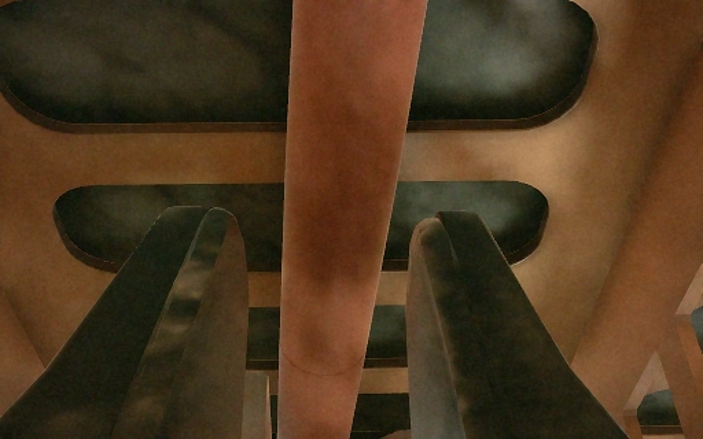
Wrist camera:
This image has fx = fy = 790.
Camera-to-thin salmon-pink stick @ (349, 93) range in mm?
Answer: 65 millimetres
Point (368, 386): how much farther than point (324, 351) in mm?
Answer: 28 millimetres
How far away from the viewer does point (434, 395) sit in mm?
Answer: 58 millimetres
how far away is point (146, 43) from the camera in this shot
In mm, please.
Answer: 80 millimetres
